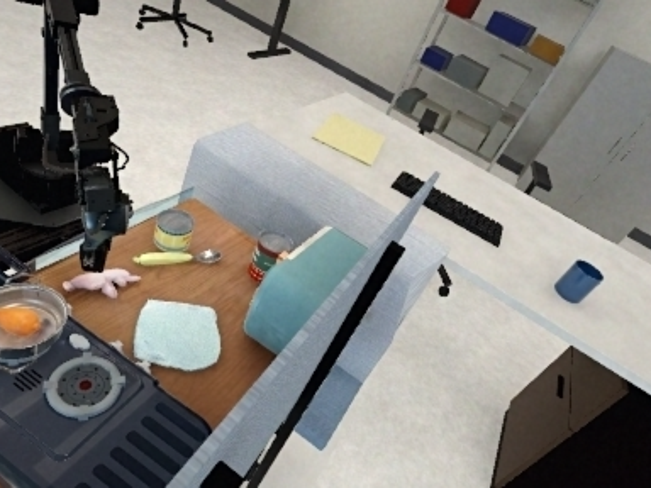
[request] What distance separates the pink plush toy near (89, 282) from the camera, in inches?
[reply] 26.9 inches
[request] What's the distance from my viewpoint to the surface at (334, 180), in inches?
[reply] 39.8 inches
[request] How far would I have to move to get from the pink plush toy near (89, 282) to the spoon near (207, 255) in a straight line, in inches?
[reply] 8.6 inches
